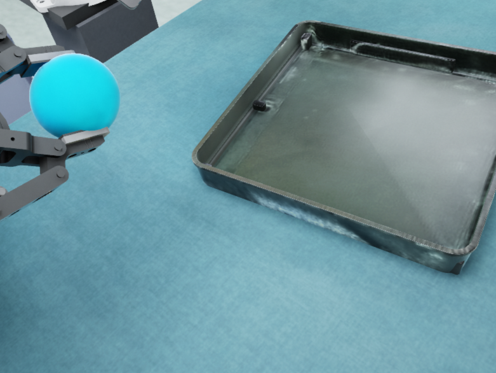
Operator: What's the grasp width for the blue ball at <67, 107>? Don't use digits.
Robot: Six centimetres
Operator: Which would the camera see as farther away: the black tray at <414, 112> or the blue ball at <67, 107>?
Robot: The black tray
